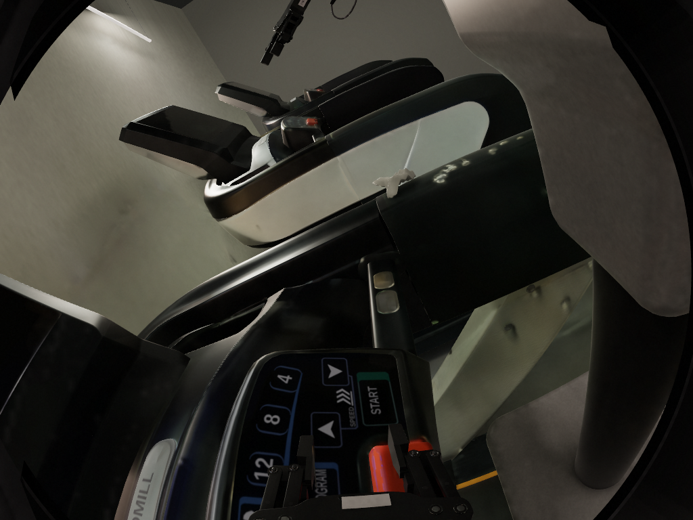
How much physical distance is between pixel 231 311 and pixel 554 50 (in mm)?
550

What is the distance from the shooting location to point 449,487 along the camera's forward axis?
0.428 feet

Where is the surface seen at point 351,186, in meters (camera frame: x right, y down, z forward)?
(0.016, -0.229, 1.091)

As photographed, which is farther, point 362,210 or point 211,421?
point 362,210

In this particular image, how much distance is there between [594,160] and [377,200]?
0.377 meters

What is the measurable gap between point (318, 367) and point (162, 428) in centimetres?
18.2

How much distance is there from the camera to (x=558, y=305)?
616mm

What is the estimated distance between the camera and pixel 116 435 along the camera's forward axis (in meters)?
0.291

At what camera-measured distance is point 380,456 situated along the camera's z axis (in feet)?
0.684

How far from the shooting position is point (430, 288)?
55.1cm

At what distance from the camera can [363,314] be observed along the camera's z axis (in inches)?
20.28

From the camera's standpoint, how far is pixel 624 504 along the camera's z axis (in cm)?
0.9

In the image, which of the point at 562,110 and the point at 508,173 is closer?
the point at 562,110

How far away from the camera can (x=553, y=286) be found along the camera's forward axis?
1.926 ft

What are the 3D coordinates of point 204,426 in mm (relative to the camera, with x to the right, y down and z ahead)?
(-132, 155, 287)

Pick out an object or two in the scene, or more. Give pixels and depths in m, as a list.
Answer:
- black treadmill crossbar [382, 288]: 0.426 m
- crumpled white wipe [392, 191]: 0.504 m

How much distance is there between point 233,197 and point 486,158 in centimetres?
81.6

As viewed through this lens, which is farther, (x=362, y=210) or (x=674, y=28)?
(x=362, y=210)
